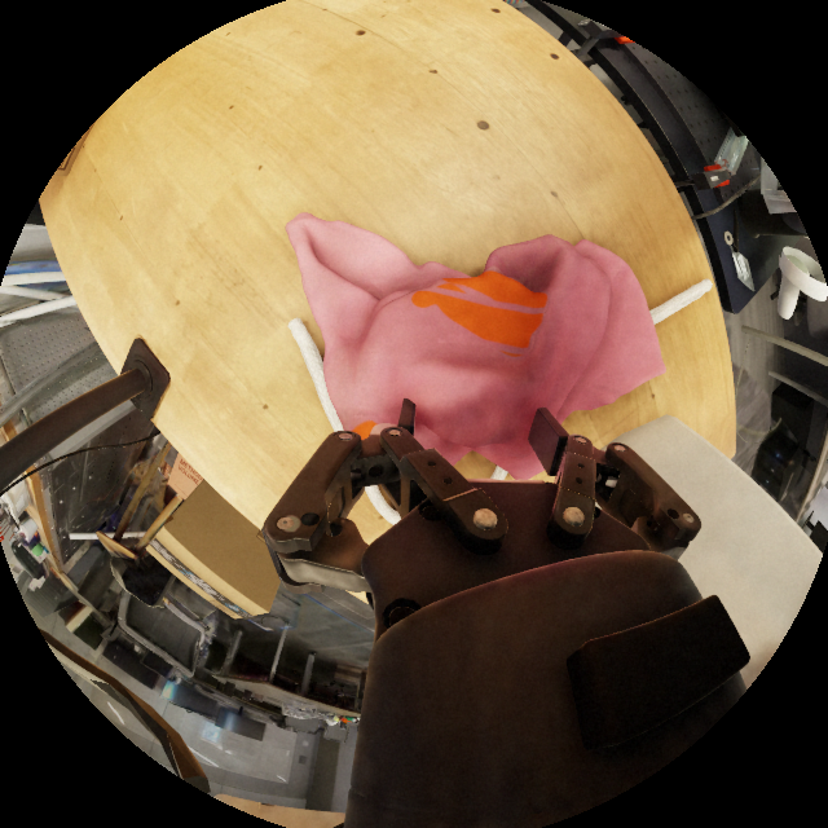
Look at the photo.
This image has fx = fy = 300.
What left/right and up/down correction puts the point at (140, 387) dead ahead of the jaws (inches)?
left 12.8 inches, up 0.1 inches

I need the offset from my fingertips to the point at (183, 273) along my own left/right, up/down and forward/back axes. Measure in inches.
left 9.8 inches, up 4.1 inches, forward 2.7 inches

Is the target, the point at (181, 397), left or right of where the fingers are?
left

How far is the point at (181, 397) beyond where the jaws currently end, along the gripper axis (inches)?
2.6 inches

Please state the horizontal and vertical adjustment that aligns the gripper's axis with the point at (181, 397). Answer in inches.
left 11.0 inches, down 0.7 inches

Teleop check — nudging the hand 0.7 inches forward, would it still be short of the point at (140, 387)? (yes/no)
yes

